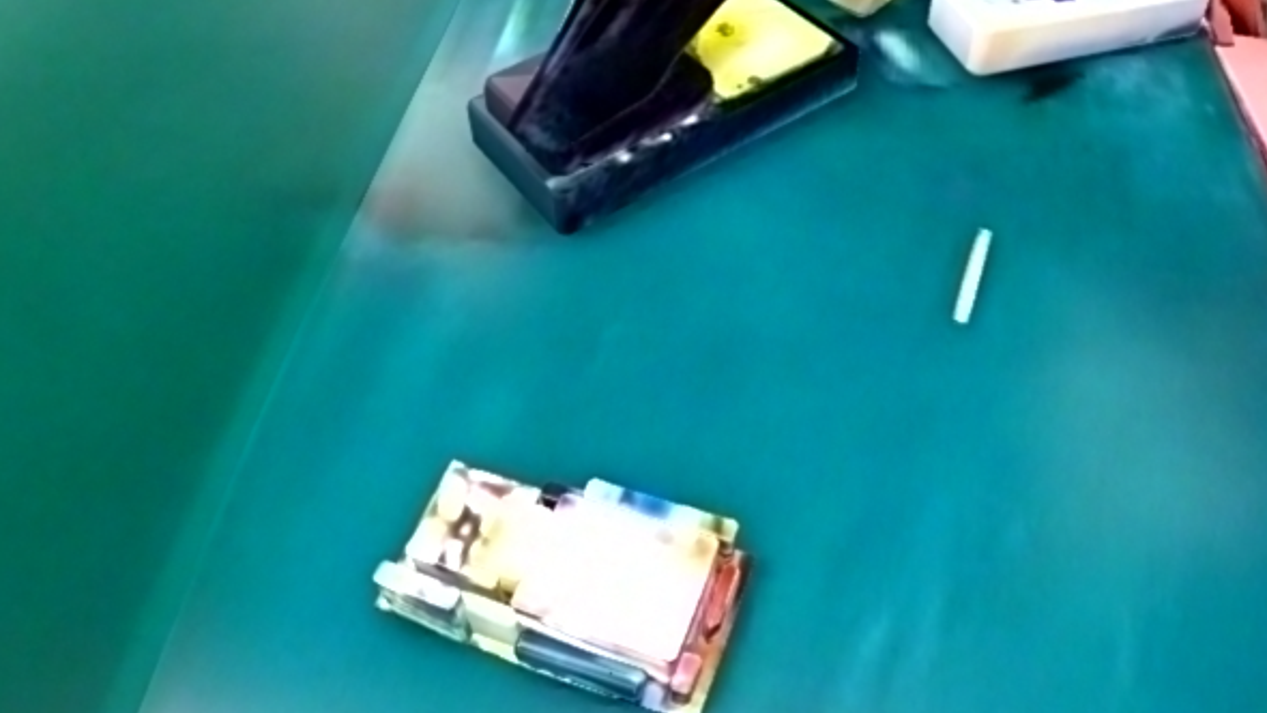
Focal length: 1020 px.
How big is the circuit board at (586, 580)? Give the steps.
Physical size ≈ 8.3 cm
Opposite edges: (419, 524), (729, 628)
Size in pixels = √((729 − 419)² + (628 − 524)²) = 327 px
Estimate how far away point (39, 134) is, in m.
0.423
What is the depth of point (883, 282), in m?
0.322
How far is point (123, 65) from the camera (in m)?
0.453
